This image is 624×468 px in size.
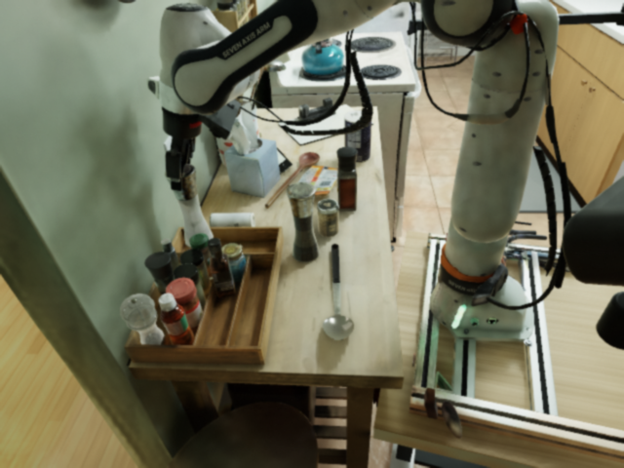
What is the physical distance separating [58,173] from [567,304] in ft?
3.53

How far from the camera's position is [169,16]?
70.4cm

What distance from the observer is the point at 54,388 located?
6.080 ft

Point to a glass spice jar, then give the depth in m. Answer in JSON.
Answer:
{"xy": [349, 165], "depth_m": 1.100}

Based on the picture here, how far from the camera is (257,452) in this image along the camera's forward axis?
3.245ft

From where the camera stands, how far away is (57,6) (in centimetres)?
64.0

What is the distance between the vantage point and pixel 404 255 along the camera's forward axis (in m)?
1.18

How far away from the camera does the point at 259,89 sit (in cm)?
204.2

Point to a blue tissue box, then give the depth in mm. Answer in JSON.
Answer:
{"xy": [244, 170], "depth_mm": 1223}

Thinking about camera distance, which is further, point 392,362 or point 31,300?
point 392,362

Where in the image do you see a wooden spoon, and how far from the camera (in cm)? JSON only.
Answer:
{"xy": [306, 157], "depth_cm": 141.2}

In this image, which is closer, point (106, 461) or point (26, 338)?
point (106, 461)

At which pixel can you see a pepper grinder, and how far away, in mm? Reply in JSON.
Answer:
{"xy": [298, 196], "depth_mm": 927}

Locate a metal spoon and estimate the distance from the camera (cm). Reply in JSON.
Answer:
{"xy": [338, 323], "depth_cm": 89.5}

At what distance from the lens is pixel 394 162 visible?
2.11 metres

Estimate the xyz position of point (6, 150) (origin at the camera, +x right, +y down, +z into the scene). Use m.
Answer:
(-0.391, -0.107, 0.551)

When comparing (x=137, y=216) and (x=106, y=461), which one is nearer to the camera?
(x=137, y=216)

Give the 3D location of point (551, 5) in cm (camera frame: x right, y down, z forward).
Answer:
(31.9, -30.4, 57.3)

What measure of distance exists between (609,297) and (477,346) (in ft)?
1.18

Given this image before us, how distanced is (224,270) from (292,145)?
28.02 inches

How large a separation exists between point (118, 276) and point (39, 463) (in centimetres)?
129.1

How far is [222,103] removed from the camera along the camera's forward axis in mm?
679
